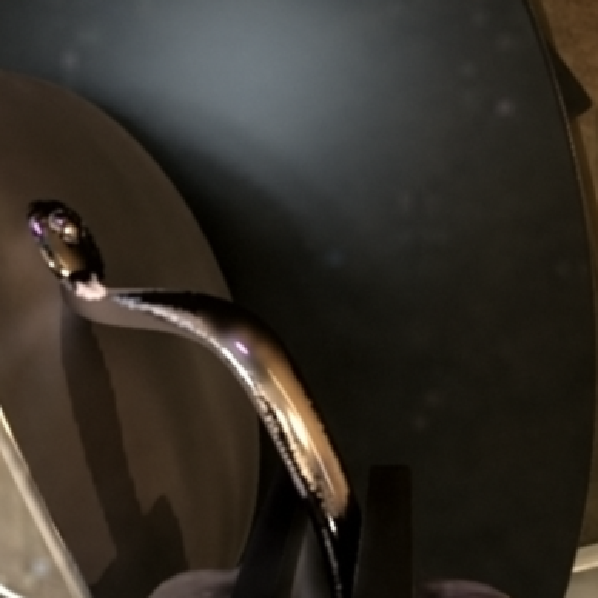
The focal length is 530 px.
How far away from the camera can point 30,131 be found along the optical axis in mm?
99

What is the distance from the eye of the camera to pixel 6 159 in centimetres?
8.6

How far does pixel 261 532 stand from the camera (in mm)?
65

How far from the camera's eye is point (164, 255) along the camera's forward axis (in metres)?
0.121

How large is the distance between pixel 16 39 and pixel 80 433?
0.167 m

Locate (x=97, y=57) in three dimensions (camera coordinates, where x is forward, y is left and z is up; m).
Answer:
(0.160, 0.070, 0.082)

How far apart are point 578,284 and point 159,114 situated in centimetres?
13.7

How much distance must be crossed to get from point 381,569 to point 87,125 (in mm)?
122

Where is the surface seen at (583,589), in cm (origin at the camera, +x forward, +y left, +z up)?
(78.2, -52.5, -53.8)

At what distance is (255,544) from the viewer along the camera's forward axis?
6.2 cm

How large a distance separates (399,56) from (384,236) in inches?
2.09

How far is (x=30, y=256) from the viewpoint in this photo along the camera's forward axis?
0.079m

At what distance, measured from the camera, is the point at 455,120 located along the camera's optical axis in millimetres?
139

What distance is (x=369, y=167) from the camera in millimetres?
147

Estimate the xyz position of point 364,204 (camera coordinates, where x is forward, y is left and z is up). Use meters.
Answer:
(0.150, -0.018, 0.027)

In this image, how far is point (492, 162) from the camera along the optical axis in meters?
0.139

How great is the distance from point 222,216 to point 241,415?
6.0cm

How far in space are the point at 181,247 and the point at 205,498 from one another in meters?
0.060
